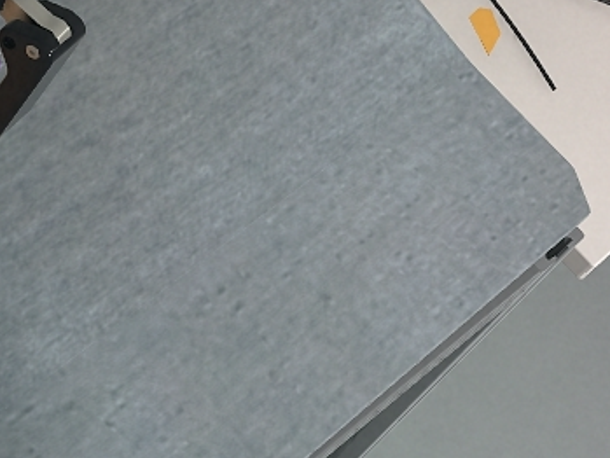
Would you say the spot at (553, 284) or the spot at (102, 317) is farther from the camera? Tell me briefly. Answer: Farther: the spot at (553, 284)
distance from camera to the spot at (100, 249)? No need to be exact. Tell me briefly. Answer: About 90 centimeters.
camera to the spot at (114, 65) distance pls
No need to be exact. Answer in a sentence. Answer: That's 95 centimeters.
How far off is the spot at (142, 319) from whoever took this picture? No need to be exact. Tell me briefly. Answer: Close to 89 centimeters.
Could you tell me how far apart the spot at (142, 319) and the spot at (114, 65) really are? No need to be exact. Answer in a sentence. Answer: It's about 15 centimeters.
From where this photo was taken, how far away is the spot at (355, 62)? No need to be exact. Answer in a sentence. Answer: The camera is 99 centimeters from the spot at (355, 62).
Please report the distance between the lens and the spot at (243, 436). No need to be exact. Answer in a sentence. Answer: It's roughly 87 centimeters from the lens.
